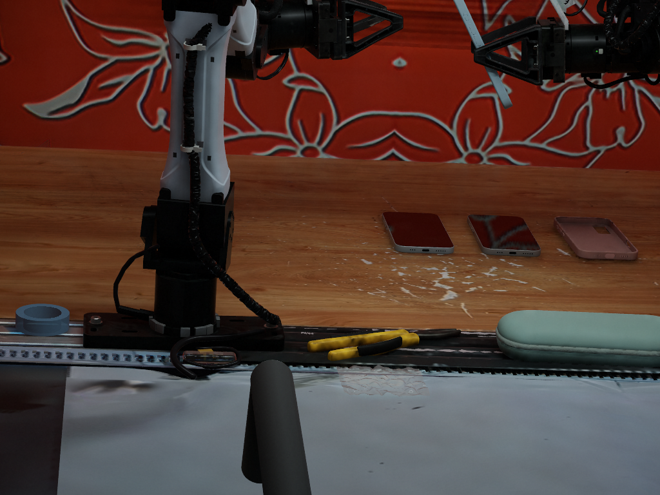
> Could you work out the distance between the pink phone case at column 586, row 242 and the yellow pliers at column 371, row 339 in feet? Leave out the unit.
1.6
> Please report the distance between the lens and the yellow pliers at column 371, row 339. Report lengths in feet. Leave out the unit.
6.5
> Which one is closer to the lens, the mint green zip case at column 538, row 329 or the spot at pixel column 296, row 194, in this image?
mint green zip case at column 538, row 329
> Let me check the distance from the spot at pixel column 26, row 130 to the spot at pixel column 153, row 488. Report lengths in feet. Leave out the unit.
3.8
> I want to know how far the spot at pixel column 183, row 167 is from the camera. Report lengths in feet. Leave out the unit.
6.3
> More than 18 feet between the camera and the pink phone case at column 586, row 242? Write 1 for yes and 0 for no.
0
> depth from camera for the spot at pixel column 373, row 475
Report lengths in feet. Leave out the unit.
5.5
